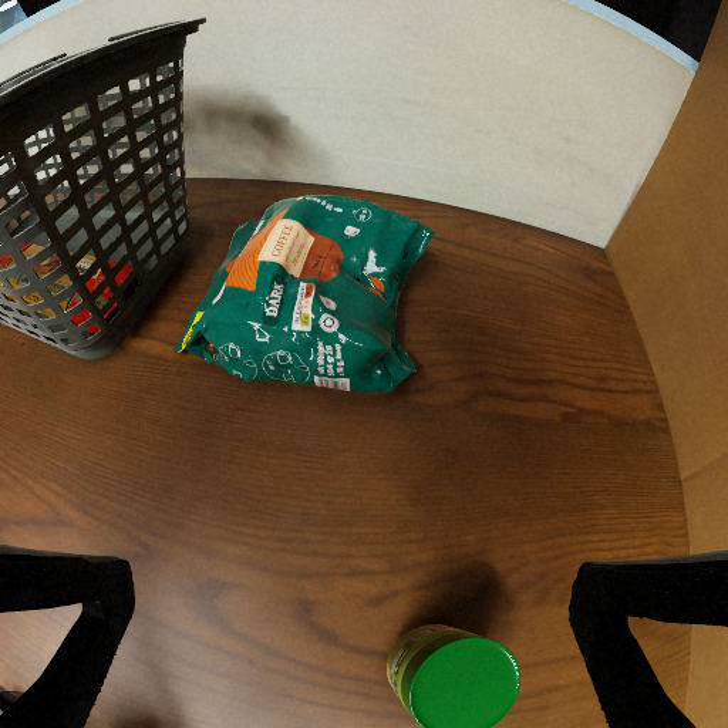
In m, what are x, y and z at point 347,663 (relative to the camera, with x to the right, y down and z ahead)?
(-0.012, 0.215, 0.204)

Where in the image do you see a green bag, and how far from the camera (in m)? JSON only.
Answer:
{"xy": [310, 265], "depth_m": 0.328}

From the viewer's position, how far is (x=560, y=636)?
0.22 meters

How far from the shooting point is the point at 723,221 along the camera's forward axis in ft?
0.84

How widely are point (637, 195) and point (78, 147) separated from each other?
828 millimetres

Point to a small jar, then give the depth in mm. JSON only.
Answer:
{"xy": [411, 641], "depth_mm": 189}

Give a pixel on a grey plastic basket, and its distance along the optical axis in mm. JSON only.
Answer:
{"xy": [124, 229], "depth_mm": 263}

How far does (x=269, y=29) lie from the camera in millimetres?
324

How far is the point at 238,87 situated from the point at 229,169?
0.473ft

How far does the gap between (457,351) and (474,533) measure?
7.09 inches

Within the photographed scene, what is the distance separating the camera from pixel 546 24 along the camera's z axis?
0.895 feet

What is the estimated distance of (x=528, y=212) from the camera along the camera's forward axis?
51.1 centimetres

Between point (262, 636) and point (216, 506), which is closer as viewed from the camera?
point (262, 636)

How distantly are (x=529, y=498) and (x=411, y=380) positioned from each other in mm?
155

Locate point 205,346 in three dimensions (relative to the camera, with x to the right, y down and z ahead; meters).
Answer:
(-0.149, -0.017, 0.323)

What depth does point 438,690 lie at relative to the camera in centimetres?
13.8

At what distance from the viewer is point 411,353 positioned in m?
0.36

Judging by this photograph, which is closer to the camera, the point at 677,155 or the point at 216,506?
the point at 216,506

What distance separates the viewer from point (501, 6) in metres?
0.27

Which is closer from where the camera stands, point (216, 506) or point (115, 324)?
point (216, 506)
